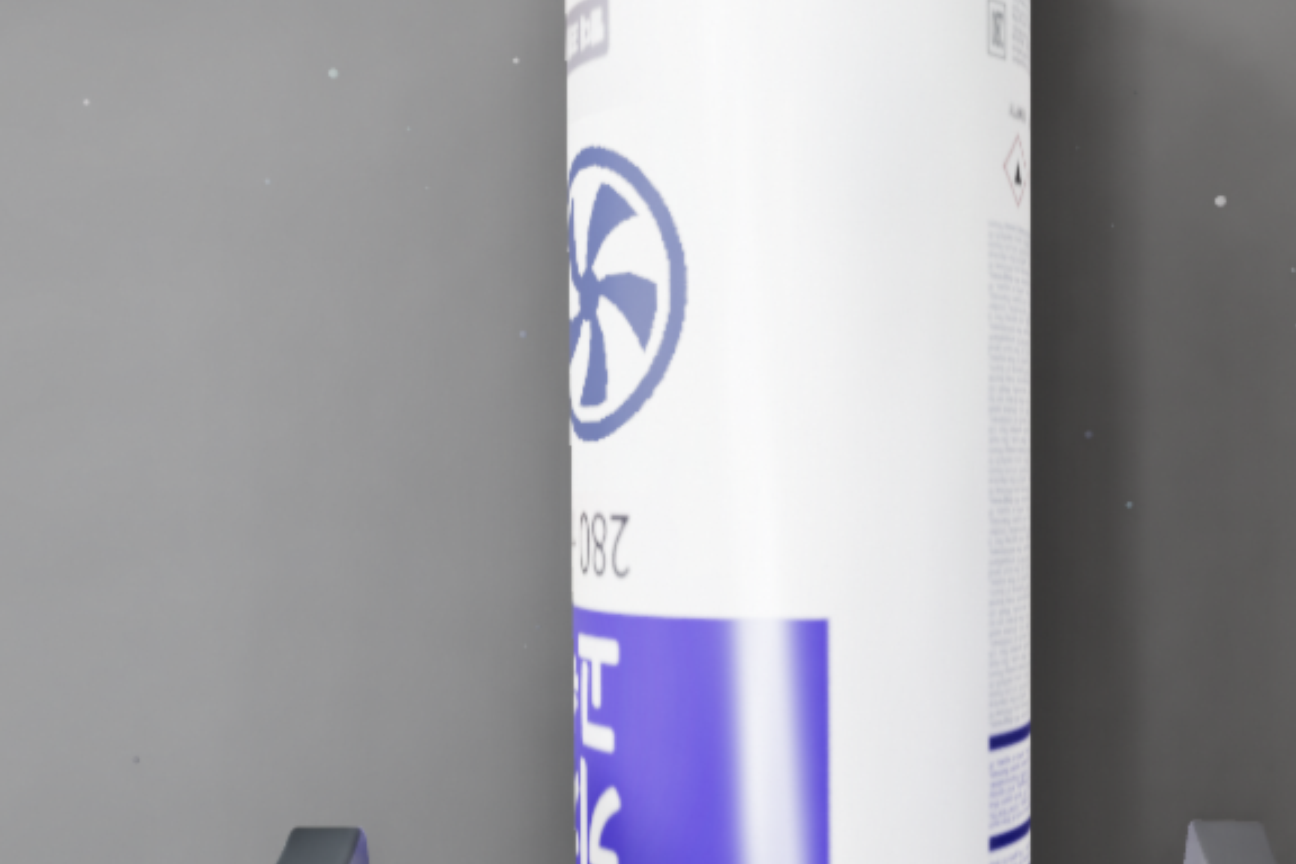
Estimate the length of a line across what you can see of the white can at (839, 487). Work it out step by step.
Physical span: about 5.7 cm
Edges: (571, 487), (1029, 487)
Span in pixels = 1029 - 571 = 458 px
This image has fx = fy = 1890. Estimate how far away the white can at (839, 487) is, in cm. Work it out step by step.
Distance from the camera = focal length * physical span / span in pixels = 1890 * 5.7 / 458 = 23.5 cm
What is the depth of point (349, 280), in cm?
27.9
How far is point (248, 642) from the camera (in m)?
0.28
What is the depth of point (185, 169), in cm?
27.8
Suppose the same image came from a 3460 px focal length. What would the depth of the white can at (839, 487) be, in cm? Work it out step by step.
Distance from the camera = focal length * physical span / span in pixels = 3460 * 5.7 / 458 = 43.1 cm
